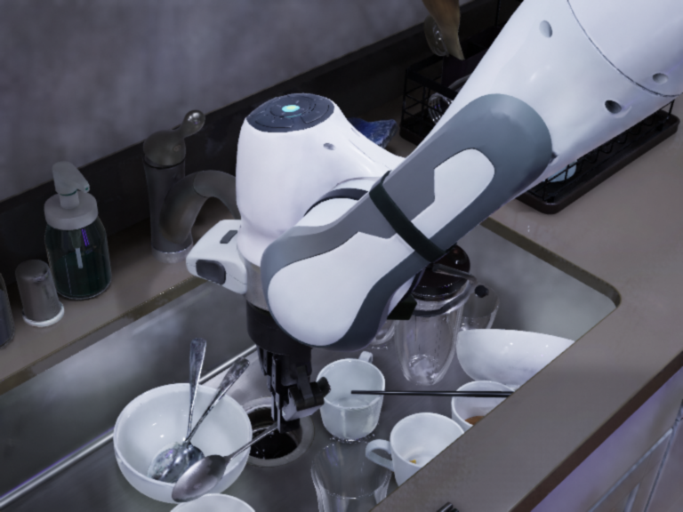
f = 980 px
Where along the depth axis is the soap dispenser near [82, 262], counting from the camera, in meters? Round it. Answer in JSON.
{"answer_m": 1.13}

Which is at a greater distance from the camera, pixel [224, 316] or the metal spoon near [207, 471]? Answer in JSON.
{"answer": "pixel [224, 316]"}

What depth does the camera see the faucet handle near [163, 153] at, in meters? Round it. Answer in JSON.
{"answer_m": 1.12}

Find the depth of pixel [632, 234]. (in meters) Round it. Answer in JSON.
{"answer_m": 1.31}

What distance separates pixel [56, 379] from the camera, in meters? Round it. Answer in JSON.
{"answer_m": 1.13}

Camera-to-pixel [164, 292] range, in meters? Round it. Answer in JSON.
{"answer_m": 1.18}

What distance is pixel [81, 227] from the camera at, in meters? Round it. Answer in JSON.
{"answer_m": 1.11}

